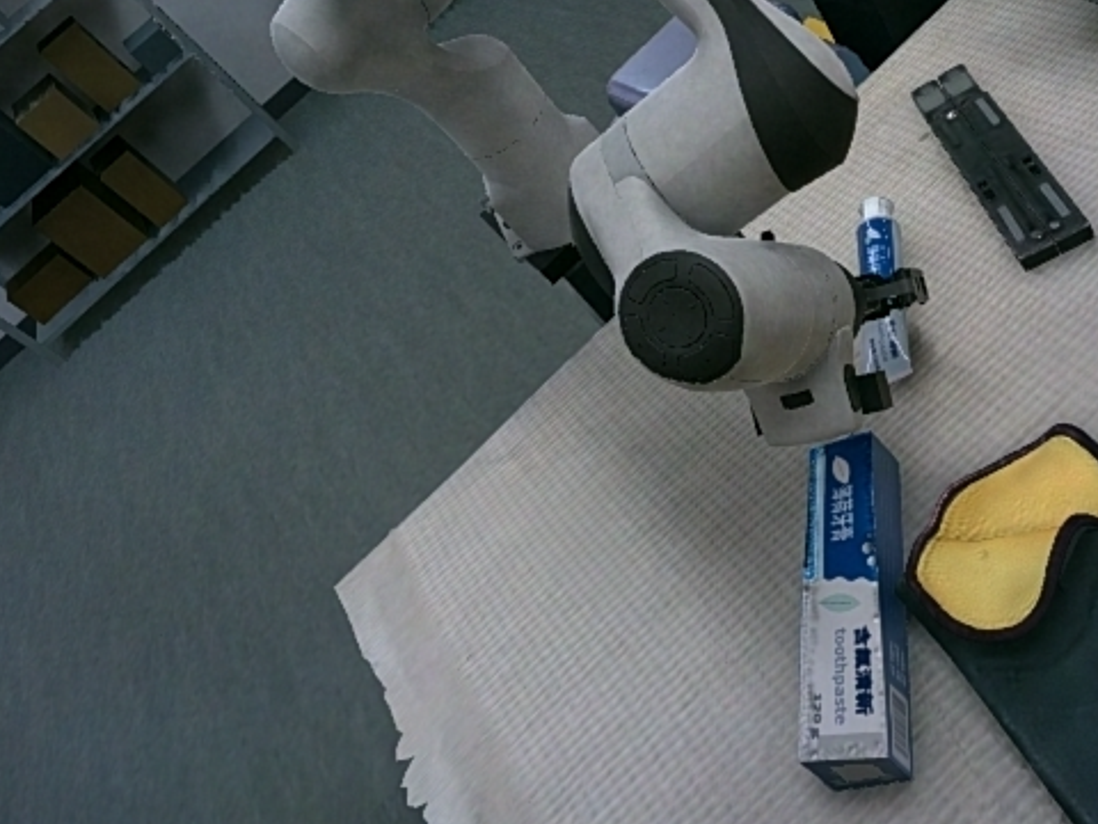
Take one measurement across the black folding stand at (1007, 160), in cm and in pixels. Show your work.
Real size ~ 6.0 cm
Edge pixels: (970, 186), (1029, 146)
Size in pixels = sqrt((1029 - 970)**2 + (186 - 146)**2) = 71 px
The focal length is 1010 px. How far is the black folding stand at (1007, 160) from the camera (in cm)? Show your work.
Distance = focal length * real size / size in pixels = 1010 * 6.0 / 71 = 85.4 cm
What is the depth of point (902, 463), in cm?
75.8
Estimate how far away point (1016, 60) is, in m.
0.984
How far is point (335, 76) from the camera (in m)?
0.948
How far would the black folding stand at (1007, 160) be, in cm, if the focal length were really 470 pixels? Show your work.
Distance = focal length * real size / size in pixels = 470 * 6.0 / 71 = 39.7 cm
